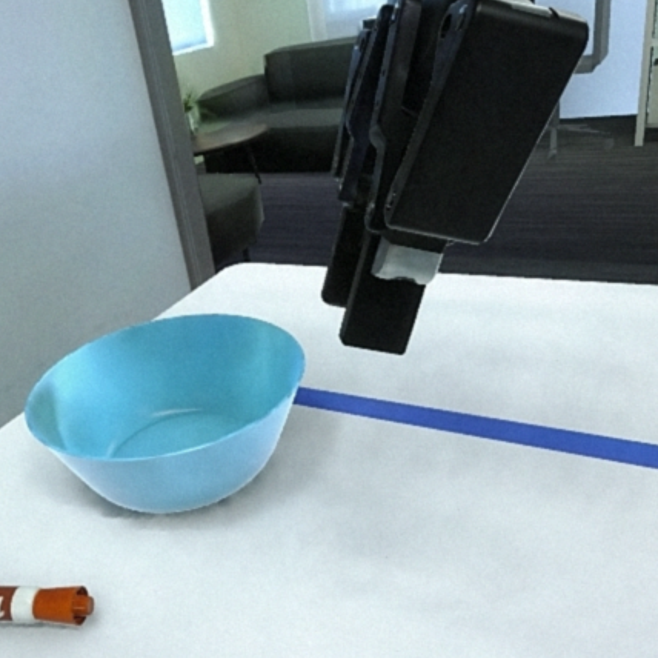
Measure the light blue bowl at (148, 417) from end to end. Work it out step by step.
Physical span: about 15.5 cm
Opposite edges: (49, 449), (302, 377)
Apparent span = sqrt((302 - 49)^2 + (449 - 377)^2) = 263 px
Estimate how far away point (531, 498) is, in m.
0.372
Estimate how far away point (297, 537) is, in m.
0.374
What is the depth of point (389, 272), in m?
0.197
